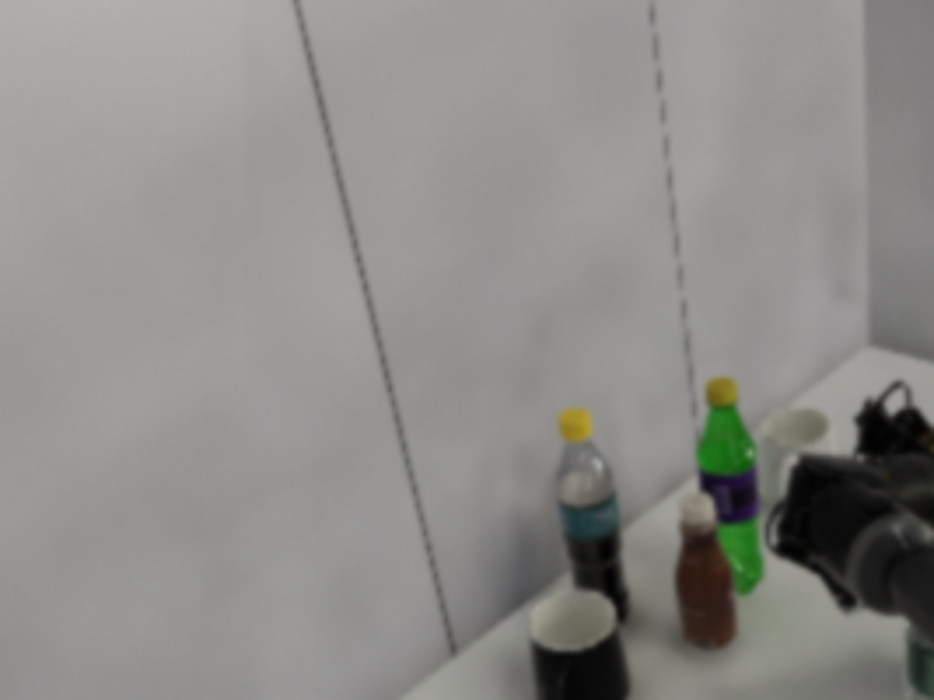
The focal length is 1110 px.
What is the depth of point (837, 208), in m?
1.474
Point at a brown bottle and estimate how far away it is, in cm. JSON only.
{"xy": [701, 582], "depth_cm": 105.1}
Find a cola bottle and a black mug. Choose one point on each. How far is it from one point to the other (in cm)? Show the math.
Cola bottle: at (585, 467), depth ~ 105.7 cm
Black mug: at (585, 684), depth ~ 100.4 cm
Difference across the image ~ 18.9 cm
Depth difference = 105.7 - 100.4 = 5.3 cm
Straight-line distance = sqrt(difference across the image**2 + depth difference**2) = sqrt(18.9**2 + 5.3**2) = 19.6 cm
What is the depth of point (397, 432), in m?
1.017
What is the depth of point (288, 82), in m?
0.865
